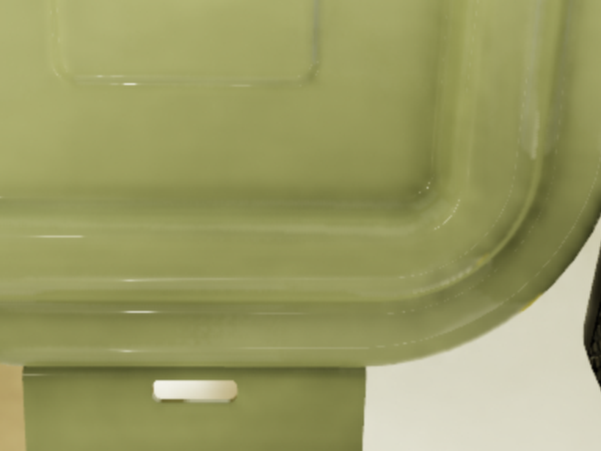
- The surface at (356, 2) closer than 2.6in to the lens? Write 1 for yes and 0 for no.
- 0
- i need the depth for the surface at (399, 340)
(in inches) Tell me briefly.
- Around 4.0in.
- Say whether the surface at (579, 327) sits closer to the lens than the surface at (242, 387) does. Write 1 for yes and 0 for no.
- 0
